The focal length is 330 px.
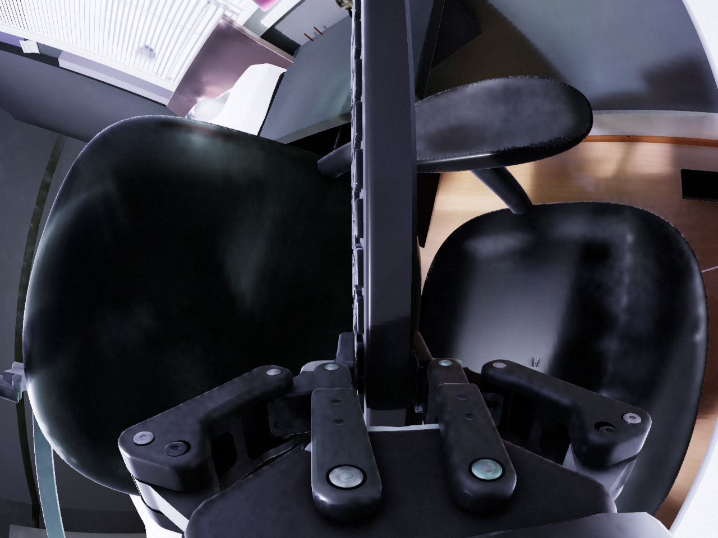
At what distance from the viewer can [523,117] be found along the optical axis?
0.904 feet

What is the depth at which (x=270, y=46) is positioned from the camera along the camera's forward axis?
0.734 metres

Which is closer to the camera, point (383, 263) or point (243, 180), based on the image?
point (383, 263)

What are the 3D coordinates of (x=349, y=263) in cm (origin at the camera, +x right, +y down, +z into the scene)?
(-1.4, -0.8, 47.4)

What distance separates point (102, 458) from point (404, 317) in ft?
1.372

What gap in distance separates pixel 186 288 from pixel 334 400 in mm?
328

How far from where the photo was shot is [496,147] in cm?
28.5

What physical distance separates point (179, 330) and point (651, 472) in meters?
0.598

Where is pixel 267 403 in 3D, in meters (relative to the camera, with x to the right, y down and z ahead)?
(-0.028, 0.042, 0.095)

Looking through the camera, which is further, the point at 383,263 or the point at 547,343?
the point at 547,343

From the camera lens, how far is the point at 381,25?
9.5cm

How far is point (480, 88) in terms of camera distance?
30.9cm

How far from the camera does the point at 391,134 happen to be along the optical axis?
0.102 m

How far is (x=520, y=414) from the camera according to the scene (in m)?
0.096

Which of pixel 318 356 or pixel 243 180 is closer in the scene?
pixel 243 180

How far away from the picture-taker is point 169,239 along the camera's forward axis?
33.6 centimetres

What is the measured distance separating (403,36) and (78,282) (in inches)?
15.00
